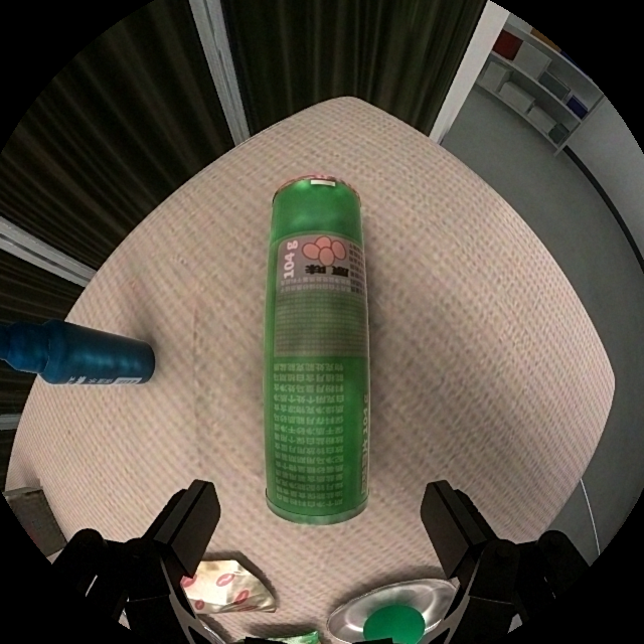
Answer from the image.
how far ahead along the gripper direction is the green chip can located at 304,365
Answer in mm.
37
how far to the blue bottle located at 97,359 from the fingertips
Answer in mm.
151
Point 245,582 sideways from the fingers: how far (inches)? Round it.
left: 3
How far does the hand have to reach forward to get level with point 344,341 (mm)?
43
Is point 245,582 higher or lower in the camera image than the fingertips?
lower
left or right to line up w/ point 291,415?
left
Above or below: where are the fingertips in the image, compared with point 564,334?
below
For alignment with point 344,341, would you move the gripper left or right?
right
